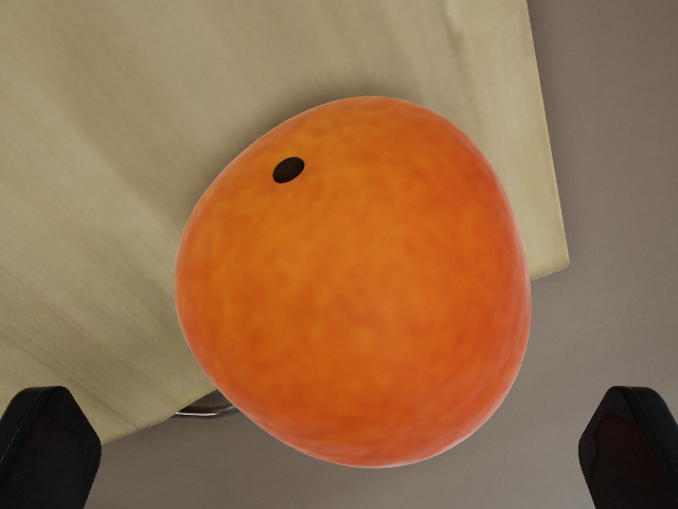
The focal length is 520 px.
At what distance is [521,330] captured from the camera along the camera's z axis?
0.10 m

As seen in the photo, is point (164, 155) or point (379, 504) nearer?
point (164, 155)

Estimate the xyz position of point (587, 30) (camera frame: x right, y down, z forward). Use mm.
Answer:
(67, -61, 140)

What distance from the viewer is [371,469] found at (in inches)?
11.30

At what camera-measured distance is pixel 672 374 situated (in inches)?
10.39

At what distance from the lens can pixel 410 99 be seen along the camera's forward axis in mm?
129

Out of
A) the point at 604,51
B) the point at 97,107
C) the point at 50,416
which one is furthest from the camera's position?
the point at 604,51

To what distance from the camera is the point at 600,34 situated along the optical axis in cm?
14.1

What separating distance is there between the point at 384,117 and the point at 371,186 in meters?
0.02

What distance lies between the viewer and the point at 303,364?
0.08 metres

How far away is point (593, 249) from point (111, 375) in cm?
18.3

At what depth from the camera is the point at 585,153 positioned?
0.17 meters

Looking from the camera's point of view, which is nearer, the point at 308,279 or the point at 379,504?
the point at 308,279

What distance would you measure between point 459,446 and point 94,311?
0.21 metres

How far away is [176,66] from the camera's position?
0.380 feet

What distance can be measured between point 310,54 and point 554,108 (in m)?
0.08

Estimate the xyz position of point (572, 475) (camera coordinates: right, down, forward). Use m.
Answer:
(0.149, 0.140, 0.329)
